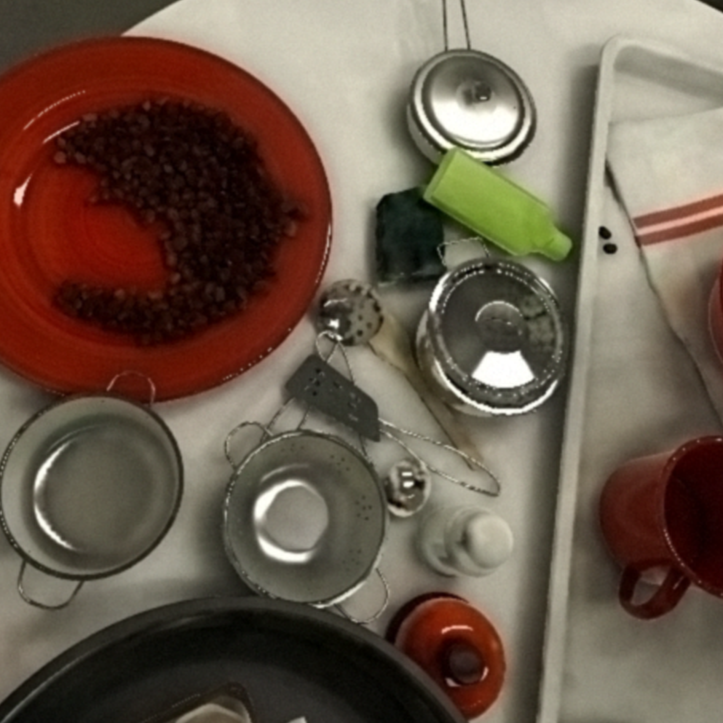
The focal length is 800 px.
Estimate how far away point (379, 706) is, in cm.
45.7
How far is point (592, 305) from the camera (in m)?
0.58
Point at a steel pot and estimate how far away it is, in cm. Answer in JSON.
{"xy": [107, 452], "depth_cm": 48.7}
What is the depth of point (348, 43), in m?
0.63
